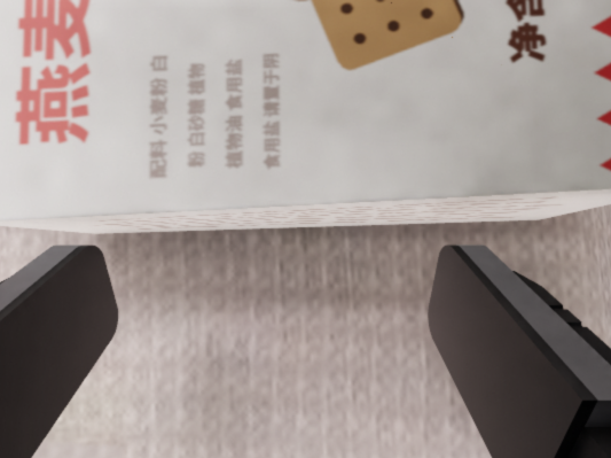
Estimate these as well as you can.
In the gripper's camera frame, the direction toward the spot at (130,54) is up.
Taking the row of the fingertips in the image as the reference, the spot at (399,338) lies below it.
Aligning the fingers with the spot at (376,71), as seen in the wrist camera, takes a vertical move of 4.0 cm up.
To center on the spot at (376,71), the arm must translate right.
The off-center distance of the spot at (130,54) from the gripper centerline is 2.9 cm to the left.
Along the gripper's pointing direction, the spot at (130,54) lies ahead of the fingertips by 1.7 cm.
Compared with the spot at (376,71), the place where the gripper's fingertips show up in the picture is lower.
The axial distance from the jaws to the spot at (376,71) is 1.5 cm.
